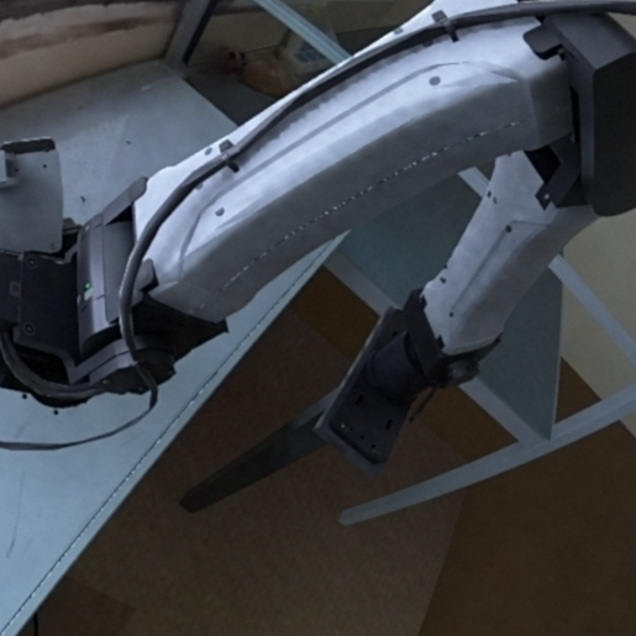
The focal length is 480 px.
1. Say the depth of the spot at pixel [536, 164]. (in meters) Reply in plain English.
Maybe 0.220 metres.
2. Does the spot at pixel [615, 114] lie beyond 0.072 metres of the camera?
yes
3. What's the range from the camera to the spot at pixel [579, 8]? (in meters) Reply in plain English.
Roughly 0.113 metres.
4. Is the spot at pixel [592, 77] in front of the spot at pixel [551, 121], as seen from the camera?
yes
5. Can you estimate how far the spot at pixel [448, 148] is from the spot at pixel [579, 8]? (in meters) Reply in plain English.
Around 0.071 metres.
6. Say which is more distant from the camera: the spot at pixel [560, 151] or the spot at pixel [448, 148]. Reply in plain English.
It's the spot at pixel [560, 151].
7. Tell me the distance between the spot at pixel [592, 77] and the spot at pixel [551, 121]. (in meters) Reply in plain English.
Estimated: 0.038 metres.
